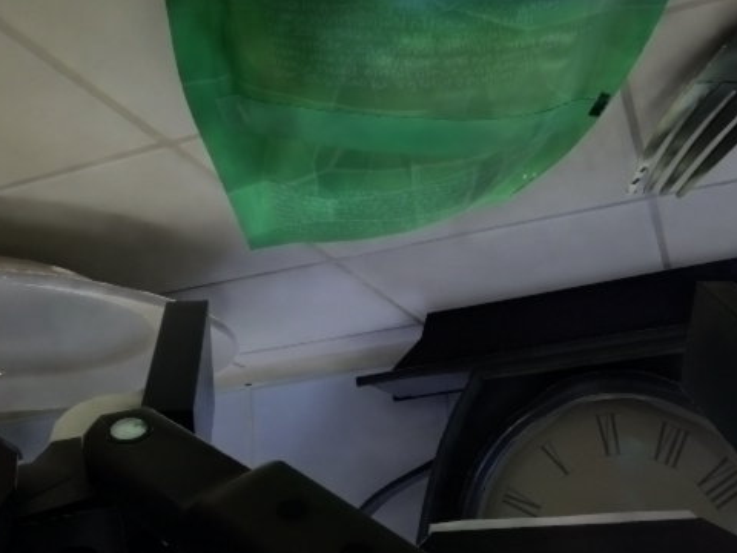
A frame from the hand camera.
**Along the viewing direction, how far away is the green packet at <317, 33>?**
15.7 cm.

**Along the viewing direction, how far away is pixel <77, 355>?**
39.7 cm.

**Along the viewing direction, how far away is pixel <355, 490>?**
46.4 cm.

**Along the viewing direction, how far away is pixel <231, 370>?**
49.9 cm.

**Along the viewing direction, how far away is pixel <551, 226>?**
31.7 cm.

